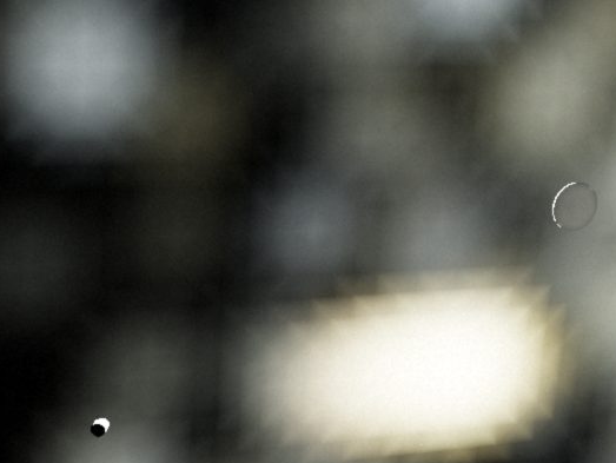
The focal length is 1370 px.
(1) Estimate the camera's range to the spot at (x=287, y=57). (in feet) No need to be exact. Number only.
Solution: 4
(2) How far does the spot at (x=469, y=51) lie from the point of view of this shot in feet? No need to be exact. Number only.
Solution: 4
(3) What's the range from the camera to the spot at (x=452, y=236) in feet? No need to be exact. Number only.
Solution: 4
(4) depth from camera for the spot at (x=33, y=231)
(in feet) No need to be exact. Number only.
Solution: 4
(5) depth of the spot at (x=219, y=233)
(in feet) No need to be exact. Number only.
Solution: 4
(6) Tell me the distance from the viewpoint to the spot at (x=328, y=250). (in feet) No need to be exact. Number only.
Solution: 4
(7) How far back from the lens is the spot at (x=492, y=75) in feet? No need to be exact. Number only.
Solution: 4
